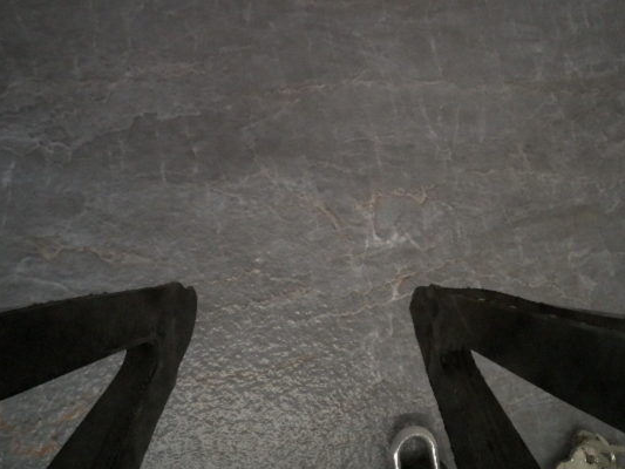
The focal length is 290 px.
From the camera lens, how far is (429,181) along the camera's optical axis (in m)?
0.169

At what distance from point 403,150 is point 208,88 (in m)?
0.110

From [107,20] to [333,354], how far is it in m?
0.199

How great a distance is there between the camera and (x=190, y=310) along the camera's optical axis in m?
0.072

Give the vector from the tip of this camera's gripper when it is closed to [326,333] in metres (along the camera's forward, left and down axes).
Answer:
(0.078, -0.009, 0.033)

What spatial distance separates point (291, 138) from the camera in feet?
0.509

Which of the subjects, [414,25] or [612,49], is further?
[612,49]

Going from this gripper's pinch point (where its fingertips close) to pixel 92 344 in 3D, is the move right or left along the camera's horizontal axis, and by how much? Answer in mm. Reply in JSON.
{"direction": "left", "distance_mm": 28}

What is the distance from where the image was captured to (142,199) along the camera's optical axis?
14.0 cm

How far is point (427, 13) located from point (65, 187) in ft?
0.716

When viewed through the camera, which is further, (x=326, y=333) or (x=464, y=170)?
(x=464, y=170)

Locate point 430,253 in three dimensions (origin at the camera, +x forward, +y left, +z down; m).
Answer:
(0.166, -0.068, 0.011)

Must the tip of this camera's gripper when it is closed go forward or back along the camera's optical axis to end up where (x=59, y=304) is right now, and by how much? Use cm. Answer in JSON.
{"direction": "back", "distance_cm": 3.9}

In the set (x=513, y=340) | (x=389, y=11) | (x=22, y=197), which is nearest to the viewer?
(x=513, y=340)

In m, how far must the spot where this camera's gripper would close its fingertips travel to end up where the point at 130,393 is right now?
0.039

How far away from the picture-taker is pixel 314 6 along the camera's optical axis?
163 mm

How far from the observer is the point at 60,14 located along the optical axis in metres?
0.138

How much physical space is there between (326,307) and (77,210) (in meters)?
0.126

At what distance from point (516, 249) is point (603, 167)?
92mm

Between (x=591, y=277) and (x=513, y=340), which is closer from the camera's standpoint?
(x=513, y=340)

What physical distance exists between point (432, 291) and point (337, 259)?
9.5 cm

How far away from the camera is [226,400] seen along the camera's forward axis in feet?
0.463

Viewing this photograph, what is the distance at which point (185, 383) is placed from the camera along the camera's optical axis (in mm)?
138

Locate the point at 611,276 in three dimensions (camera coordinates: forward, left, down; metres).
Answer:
(0.190, -0.198, 0.028)

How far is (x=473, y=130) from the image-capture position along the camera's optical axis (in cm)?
17.7

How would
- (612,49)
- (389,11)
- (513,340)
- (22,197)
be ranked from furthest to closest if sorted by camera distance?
(612,49), (389,11), (22,197), (513,340)

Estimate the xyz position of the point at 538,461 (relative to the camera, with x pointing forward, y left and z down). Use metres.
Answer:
(0.171, -0.135, 0.135)
